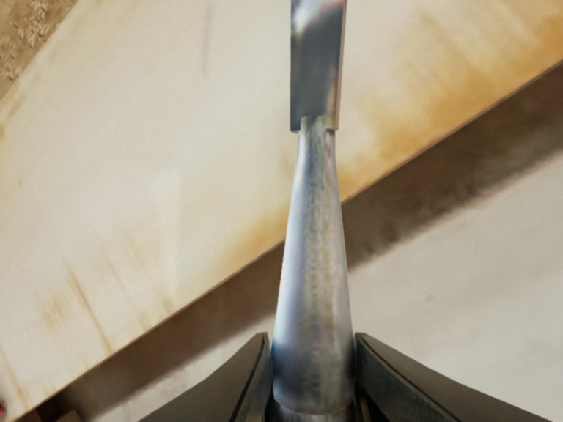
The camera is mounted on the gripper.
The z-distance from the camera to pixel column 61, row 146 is 18.6 cm.
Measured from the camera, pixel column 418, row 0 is 11.9 cm away.
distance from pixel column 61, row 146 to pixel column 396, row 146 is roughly 20.3 cm
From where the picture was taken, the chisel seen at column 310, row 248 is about 7.0 cm away.
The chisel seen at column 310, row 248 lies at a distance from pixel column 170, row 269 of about 11.9 cm.
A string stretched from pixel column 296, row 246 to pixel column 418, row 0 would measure 12.0 cm.
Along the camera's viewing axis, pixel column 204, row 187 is 15.4 cm out.
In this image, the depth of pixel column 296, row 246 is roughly 7.2 cm.
